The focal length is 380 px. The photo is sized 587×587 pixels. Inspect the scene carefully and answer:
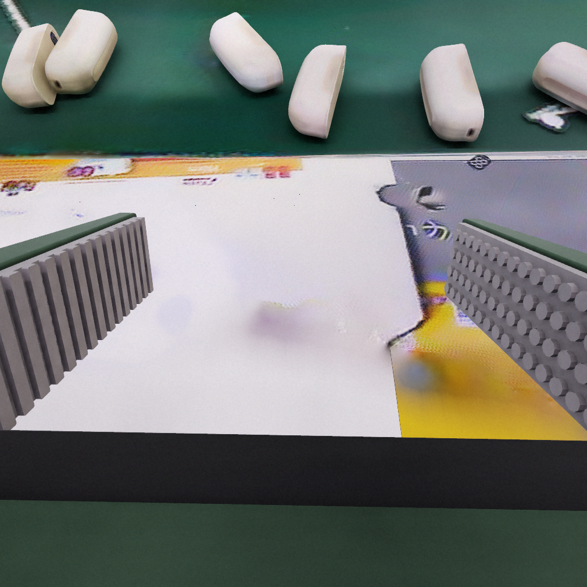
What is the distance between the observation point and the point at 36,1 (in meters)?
0.481

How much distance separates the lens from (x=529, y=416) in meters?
0.221

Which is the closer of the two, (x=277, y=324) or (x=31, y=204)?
(x=277, y=324)

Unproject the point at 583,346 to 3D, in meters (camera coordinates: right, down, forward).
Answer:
(0.045, 0.008, 0.059)

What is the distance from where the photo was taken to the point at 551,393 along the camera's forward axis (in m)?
0.066

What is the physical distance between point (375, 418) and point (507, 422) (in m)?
0.077

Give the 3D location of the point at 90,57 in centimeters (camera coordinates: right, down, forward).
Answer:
(-20.1, -23.4, 37.2)

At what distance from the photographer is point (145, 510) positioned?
0.019 meters

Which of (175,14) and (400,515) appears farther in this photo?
(175,14)

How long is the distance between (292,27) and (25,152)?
12.59 inches

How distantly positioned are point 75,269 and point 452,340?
0.228m

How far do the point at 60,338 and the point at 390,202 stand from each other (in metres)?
0.275

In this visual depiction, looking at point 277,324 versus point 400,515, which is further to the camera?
point 277,324

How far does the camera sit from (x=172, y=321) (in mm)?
254

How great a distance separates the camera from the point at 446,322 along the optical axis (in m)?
0.250

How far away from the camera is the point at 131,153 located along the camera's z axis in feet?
1.128

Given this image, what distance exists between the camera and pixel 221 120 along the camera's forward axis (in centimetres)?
36.3
